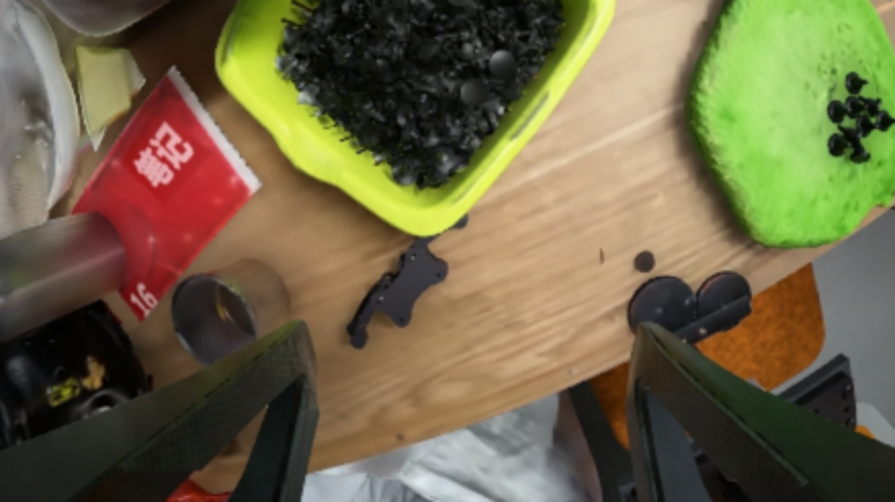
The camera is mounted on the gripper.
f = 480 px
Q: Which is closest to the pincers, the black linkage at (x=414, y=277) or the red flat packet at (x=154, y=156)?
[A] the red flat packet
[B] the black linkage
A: [B]
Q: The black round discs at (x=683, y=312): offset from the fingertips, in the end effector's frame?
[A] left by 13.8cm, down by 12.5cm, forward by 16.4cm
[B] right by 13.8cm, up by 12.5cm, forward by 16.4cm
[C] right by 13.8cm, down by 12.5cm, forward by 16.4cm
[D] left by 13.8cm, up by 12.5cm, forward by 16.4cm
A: [C]
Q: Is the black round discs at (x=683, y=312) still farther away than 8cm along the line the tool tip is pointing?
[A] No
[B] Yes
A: [B]
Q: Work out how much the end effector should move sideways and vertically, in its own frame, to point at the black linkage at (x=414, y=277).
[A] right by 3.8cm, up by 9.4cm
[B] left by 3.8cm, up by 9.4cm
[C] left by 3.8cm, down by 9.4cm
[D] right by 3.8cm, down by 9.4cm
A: [C]
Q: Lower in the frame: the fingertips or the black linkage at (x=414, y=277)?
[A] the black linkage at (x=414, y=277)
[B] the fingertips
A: [B]
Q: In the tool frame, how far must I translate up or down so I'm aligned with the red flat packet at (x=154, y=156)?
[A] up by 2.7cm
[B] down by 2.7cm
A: [B]
